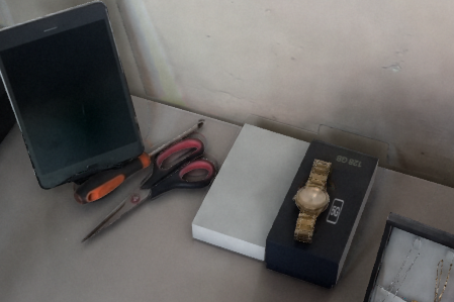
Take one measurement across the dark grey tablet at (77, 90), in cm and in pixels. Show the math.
True size ≈ 13.6 cm
Endpoints: (14, 112), (125, 75)
Apparent size = √((125 − 14)² + (112 − 75)²) = 117 px
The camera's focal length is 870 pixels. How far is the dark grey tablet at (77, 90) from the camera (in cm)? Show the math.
Distance = focal length × true size / apparent size = 870 × 13.6 / 117 = 101.1 cm
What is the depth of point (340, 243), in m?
1.000
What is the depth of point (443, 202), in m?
1.116
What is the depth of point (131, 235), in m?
1.059
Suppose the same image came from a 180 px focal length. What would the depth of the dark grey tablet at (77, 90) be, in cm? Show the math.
Distance = focal length × true size / apparent size = 180 × 13.6 / 117 = 20.9 cm
